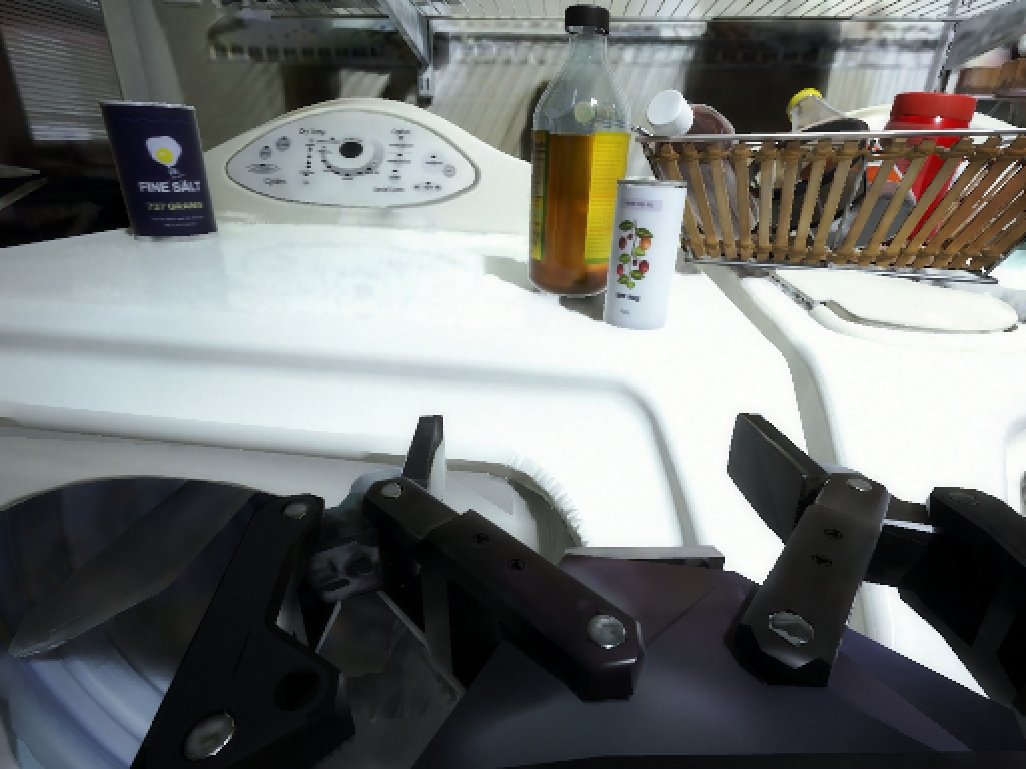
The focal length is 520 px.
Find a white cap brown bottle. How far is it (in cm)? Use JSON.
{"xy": [702, 125], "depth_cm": 41.0}
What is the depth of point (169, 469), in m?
0.31
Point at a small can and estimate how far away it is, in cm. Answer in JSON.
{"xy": [642, 303], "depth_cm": 31.9}
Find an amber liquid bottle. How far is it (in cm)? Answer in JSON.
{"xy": [588, 87], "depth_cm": 34.5}
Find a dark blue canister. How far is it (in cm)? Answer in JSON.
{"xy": [167, 209], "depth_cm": 56.0}
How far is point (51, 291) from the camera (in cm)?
37.3
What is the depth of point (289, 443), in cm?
29.3
